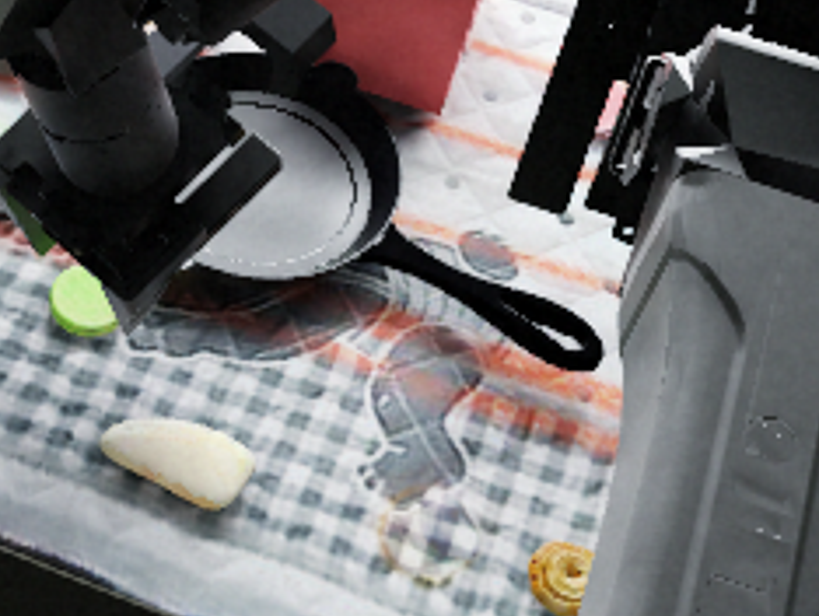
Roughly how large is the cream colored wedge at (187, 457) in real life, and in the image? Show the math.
Actual span ≈ 6.7 cm
Opposite edges: (119, 423), (244, 486)
Span in pixels = √((244 - 119)² + (486 - 423)²) = 140 px
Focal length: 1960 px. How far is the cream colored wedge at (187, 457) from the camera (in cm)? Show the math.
Depth = focal length · actual span / span in pixels = 1960 · 6.7 / 140 = 93.8 cm
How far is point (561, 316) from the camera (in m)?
0.964
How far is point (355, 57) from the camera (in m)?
1.064
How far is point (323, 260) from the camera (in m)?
1.007
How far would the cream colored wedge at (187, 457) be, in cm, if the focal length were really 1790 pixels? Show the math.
Depth = focal length · actual span / span in pixels = 1790 · 6.7 / 140 = 85.7 cm
